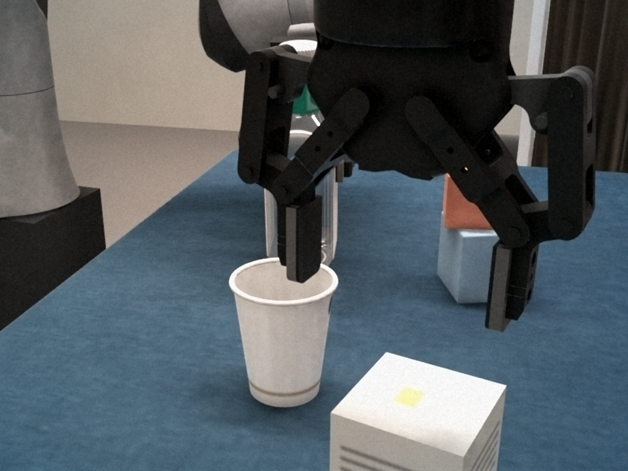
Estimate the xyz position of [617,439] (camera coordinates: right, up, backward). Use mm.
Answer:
(199, -134, -515)

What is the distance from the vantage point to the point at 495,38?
10.84 inches

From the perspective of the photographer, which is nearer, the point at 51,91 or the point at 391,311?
the point at 391,311

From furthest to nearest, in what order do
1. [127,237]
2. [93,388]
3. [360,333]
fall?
1. [127,237]
2. [360,333]
3. [93,388]

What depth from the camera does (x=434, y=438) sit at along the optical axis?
13.12 inches

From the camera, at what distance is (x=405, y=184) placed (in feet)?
3.347

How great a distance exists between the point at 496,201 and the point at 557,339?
38.3 centimetres

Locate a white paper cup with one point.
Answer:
(286,344)

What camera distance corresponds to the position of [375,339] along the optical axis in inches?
25.04

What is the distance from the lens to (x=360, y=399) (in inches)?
14.17

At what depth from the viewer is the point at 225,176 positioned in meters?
1.050

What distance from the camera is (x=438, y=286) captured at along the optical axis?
2.400ft

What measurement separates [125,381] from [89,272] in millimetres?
213

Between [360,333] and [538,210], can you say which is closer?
[538,210]

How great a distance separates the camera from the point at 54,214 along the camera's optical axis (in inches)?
36.18

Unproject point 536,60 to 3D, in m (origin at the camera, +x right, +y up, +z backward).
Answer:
(0.364, 0.287, -1.283)

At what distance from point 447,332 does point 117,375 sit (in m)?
0.271

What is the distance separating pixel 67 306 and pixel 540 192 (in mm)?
605
